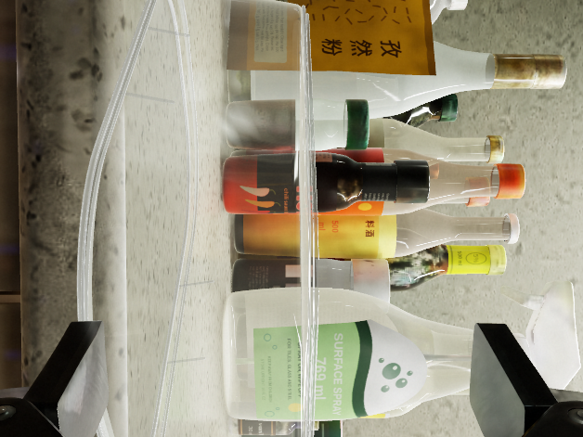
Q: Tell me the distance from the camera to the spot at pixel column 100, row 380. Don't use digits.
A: one hundred sixty millimetres
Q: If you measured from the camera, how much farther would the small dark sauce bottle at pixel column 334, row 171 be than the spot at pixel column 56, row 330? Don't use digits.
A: three hundred nineteen millimetres
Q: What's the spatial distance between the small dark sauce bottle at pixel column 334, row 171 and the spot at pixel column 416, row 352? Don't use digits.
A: one hundred fifty millimetres
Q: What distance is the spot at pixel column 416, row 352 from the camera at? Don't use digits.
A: five hundred forty-three millimetres
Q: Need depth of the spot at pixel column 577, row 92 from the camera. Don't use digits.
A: eight hundred fifteen millimetres
